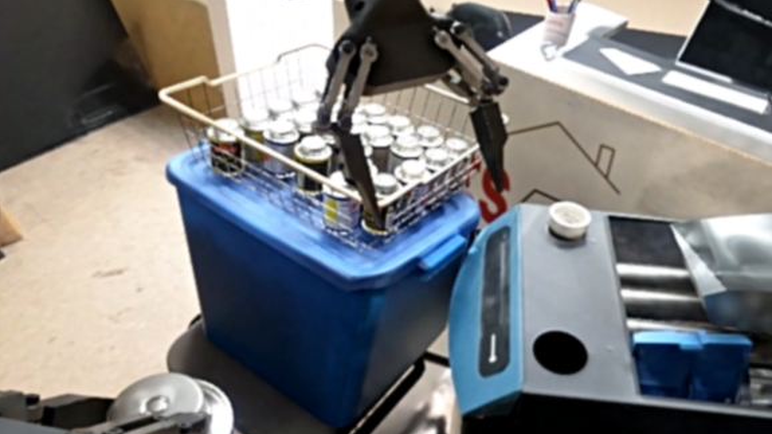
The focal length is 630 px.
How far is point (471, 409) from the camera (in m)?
0.99
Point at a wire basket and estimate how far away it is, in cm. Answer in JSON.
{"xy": [337, 188], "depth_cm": 99.1}
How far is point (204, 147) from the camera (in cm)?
132.9
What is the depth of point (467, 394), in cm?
101.4
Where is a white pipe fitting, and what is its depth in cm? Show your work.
Position in the image: (560, 218)
Edge pixels: (548, 215), (586, 228)
Size in pixels = √((586 − 548)² + (228 − 215)²) = 40 px
True size ≈ 7.5 cm
Depth = focal length × true size ÷ size in pixels = 630 × 7.5 ÷ 40 = 118.1 cm
